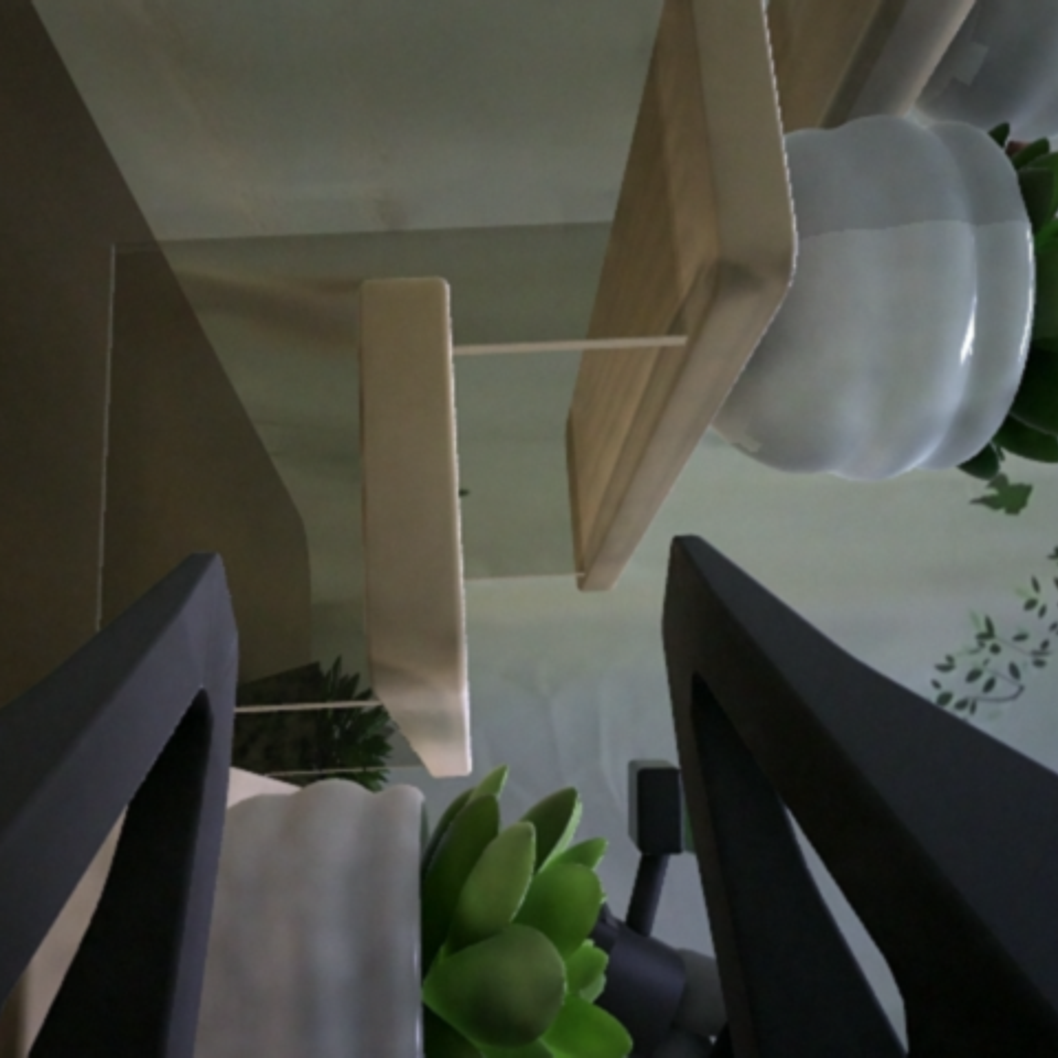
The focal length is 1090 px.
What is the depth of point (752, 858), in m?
0.102
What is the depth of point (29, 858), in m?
0.068
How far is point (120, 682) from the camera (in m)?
0.084
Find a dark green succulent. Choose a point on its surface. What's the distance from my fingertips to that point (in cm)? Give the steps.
Where the fingertips would meet: at (448, 587), depth: about 12.0 cm
Dark green succulent: at (935, 360), depth: about 16.4 cm
Ahead = object depth - fingertip depth = 16.4 - 12.0 = 4.4 cm
Right of the fingertips: about 7.2 cm
Down from the fingertips: about -3.2 cm
Distance = sqrt(ahead^2 + right^2 + down^2) = sqrt(4.4^2 + 7.2^2 + (-3.2)^2) = 9.0 cm
